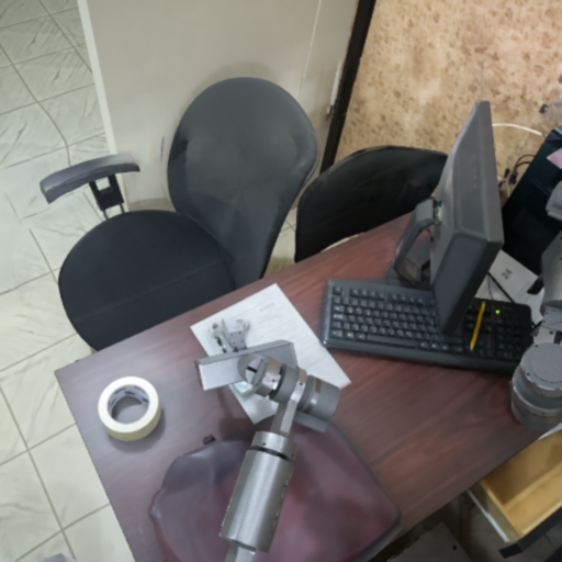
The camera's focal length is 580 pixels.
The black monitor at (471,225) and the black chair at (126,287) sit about 967 millimeters from each other.
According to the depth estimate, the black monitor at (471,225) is 1002 millimeters from the camera.
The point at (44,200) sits 2318 millimeters from the camera.
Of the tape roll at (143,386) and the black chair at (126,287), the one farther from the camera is the black chair.
